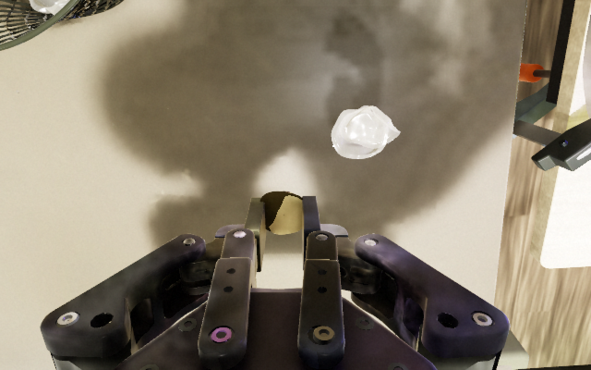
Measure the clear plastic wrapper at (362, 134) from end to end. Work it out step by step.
Physical size ~ 4.3 cm
Edge pixels: (341, 112), (379, 152)
Apparent size = sqrt((379 - 341)**2 + (152 - 112)**2) = 55 px
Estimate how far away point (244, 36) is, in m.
0.269
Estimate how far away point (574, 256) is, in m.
0.397
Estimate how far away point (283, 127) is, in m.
0.294
